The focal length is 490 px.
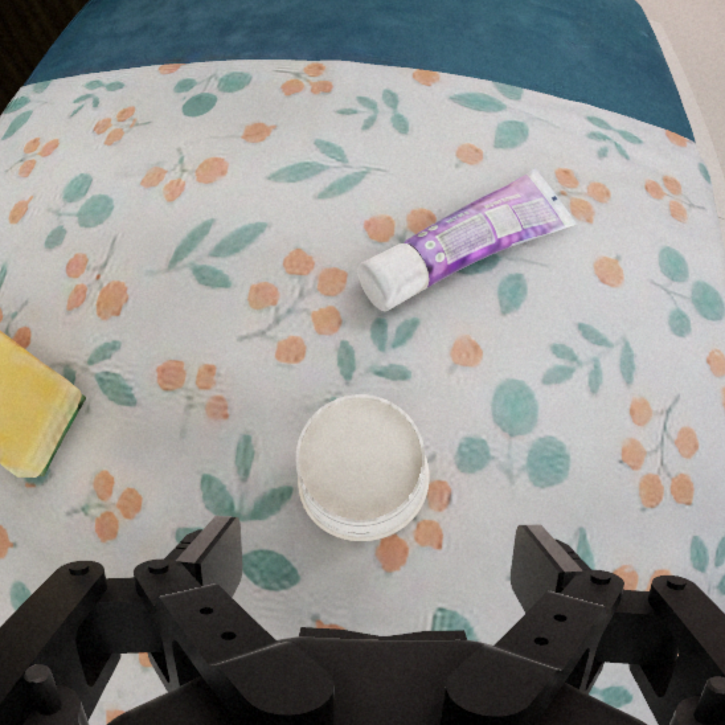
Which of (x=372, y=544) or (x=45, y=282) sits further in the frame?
(x=45, y=282)

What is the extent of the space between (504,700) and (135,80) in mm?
530

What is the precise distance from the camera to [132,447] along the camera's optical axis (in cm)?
28.3

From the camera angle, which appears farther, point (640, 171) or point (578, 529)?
point (640, 171)

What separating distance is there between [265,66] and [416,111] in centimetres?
14.8

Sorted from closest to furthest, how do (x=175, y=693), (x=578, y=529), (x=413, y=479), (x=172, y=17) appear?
1. (x=175, y=693)
2. (x=413, y=479)
3. (x=578, y=529)
4. (x=172, y=17)

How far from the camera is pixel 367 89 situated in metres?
0.38

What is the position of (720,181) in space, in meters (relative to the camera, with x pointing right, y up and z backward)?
(1.101, 0.600, -1.187)

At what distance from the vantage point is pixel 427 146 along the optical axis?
352mm

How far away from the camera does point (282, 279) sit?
31.6 centimetres

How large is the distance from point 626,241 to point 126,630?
1.235 feet

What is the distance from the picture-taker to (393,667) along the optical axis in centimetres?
6.8

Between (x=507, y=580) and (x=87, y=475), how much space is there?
0.880 ft

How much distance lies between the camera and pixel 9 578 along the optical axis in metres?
0.25

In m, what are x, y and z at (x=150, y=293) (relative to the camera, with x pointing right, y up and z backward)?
(-0.146, 0.050, -0.316)

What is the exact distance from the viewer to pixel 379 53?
1.296ft

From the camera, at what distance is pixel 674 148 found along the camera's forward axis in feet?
1.19
